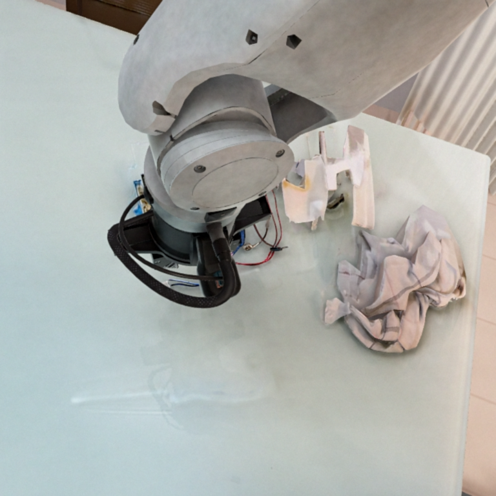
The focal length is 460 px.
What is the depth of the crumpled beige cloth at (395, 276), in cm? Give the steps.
Real size: about 11.6 cm
Opposite edges: (358, 253), (443, 307)
Size in the image = sqrt((443 - 358)^2 + (307 - 253)^2) = 101 px
Depth = focal length * real size / size in the image = 460 * 11.6 / 101 = 52.8 cm
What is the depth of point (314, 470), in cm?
44.7
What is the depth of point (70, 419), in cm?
45.2
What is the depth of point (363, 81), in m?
0.22
